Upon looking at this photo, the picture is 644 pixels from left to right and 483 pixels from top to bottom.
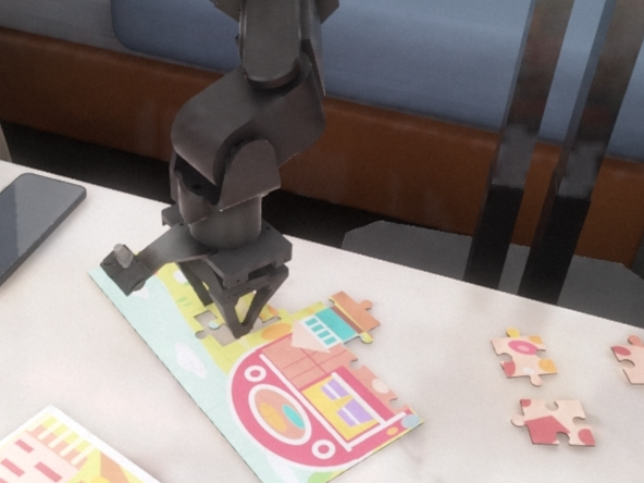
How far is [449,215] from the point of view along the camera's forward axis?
2.082 meters

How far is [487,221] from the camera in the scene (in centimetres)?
125.0

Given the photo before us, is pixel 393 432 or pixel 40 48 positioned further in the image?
pixel 40 48

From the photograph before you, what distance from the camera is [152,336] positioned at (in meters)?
0.725

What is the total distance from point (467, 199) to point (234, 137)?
1523 mm

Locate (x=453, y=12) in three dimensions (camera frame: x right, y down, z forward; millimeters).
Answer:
(302, -528, 1900)

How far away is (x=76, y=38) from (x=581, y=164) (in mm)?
1481

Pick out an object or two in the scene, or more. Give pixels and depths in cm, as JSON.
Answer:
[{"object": "partly assembled jigsaw puzzle", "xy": [271, 420], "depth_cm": 66.3}, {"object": "black phone", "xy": [37, 214], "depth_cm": 83.7}]

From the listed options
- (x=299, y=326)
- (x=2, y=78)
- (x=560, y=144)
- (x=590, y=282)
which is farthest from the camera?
(x=2, y=78)

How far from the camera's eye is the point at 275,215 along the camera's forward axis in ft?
6.939

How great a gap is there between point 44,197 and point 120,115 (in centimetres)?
142.0

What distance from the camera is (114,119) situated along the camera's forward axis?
2.238 metres

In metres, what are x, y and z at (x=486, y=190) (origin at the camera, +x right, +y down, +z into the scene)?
(0.248, -0.076, 1.249)

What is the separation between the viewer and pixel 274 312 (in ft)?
2.388

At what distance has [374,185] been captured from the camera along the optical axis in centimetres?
209.9

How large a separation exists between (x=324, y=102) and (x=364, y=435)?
1461 mm

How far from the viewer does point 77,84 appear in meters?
2.208

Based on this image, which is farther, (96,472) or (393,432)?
(393,432)
